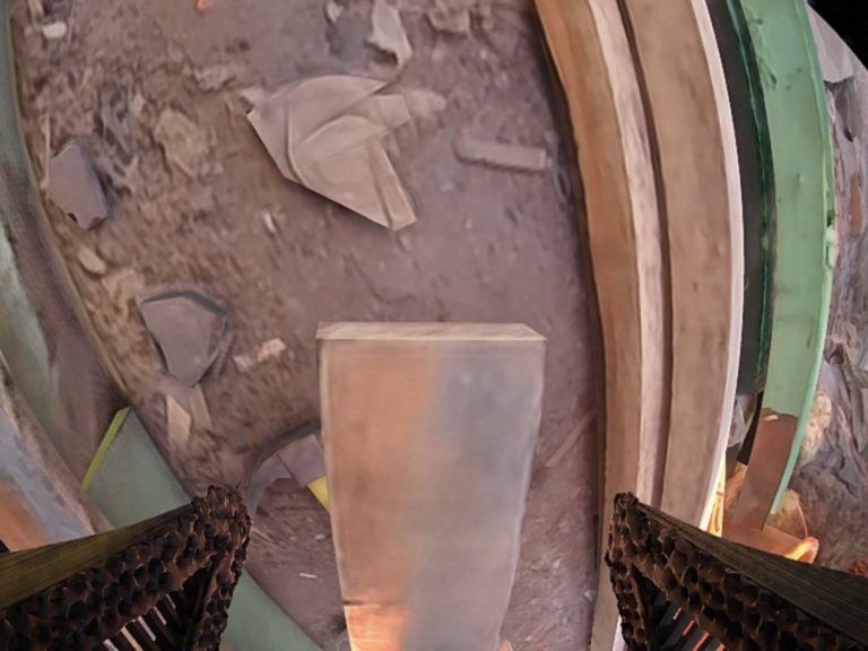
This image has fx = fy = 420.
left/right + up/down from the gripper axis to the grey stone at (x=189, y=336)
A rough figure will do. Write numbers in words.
left fourteen centimetres, up zero centimetres
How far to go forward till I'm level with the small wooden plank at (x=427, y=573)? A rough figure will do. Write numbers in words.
two centimetres
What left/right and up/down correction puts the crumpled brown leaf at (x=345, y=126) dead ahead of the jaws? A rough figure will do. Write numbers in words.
left four centimetres, up eleven centimetres
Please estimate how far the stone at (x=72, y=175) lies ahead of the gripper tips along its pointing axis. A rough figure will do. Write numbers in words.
eleven centimetres
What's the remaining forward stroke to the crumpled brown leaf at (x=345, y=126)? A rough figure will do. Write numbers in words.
fourteen centimetres
